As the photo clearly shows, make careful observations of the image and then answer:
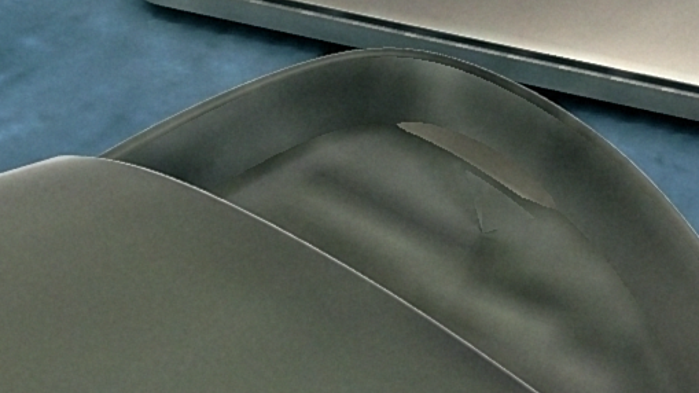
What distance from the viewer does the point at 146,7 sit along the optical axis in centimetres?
15.5

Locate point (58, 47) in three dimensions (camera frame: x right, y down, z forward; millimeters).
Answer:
(-55, -28, 142)

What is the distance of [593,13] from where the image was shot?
144 millimetres

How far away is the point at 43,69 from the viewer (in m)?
0.136

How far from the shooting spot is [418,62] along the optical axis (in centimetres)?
9.8

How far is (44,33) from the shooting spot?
0.145 m

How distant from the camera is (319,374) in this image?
0.039 m

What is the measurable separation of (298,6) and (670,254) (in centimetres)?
8.8

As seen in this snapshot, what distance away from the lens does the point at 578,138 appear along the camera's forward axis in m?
0.088

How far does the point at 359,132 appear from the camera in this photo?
101mm

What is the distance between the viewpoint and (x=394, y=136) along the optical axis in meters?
0.101

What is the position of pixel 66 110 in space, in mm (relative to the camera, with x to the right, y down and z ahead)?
(-48, -15, 129)

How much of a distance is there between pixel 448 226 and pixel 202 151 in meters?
0.033

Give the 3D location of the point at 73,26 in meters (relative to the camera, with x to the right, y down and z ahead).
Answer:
(-0.054, -0.033, 0.147)
